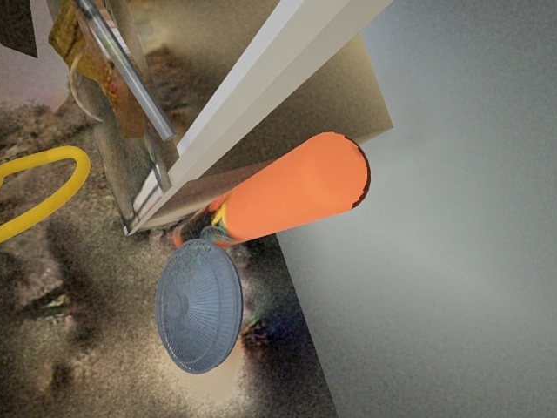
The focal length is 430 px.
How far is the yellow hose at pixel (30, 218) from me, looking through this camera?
54.4 cm

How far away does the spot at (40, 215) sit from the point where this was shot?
55.3 cm

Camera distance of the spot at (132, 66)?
58.2 cm

